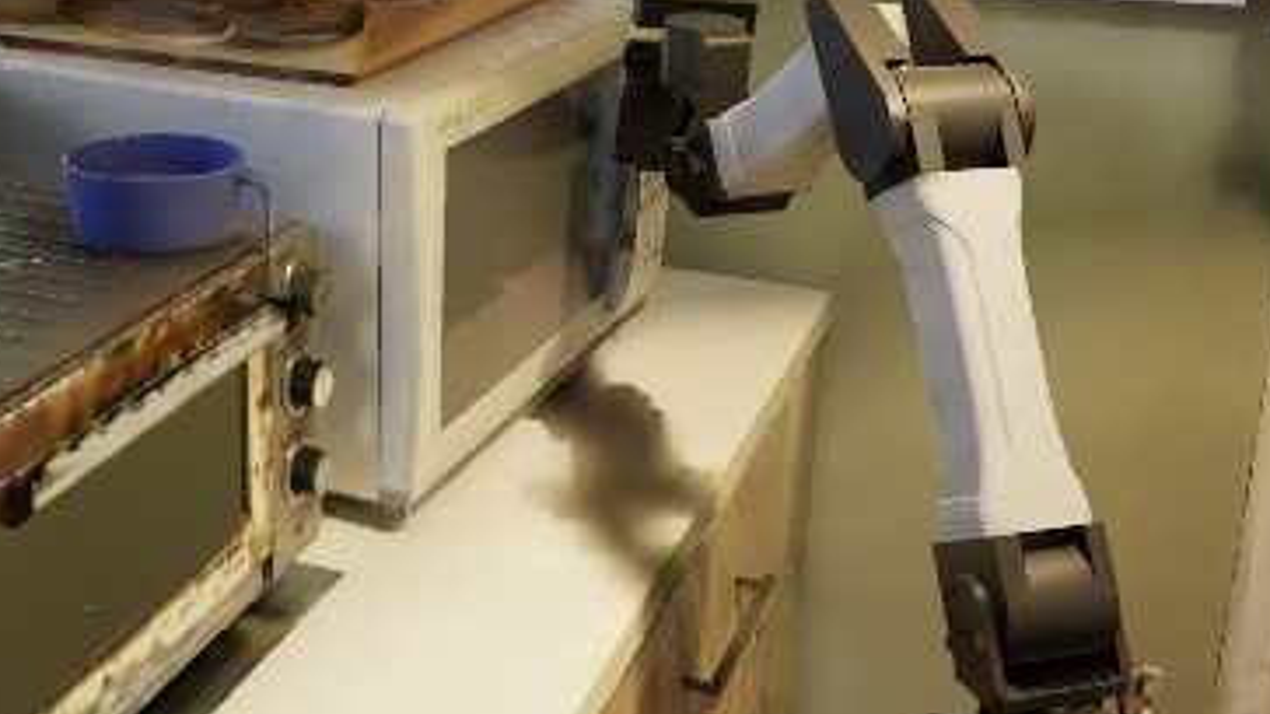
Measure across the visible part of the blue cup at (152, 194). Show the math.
Physical size ≈ 12.0 cm
Edge pixels: (70, 201), (275, 184)
Size in the image = sqrt((275 - 70)^2 + (201 - 184)^2) = 206 px
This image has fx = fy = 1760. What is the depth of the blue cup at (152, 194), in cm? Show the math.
Distance from the camera = focal length * physical size / size in the image = 1760 * 12.0 / 206 = 102.5 cm
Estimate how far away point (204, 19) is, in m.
1.412
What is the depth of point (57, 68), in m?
1.269
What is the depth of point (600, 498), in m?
1.295
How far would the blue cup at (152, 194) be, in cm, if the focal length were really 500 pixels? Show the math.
Distance from the camera = focal length * physical size / size in the image = 500 * 12.0 / 206 = 29.1 cm
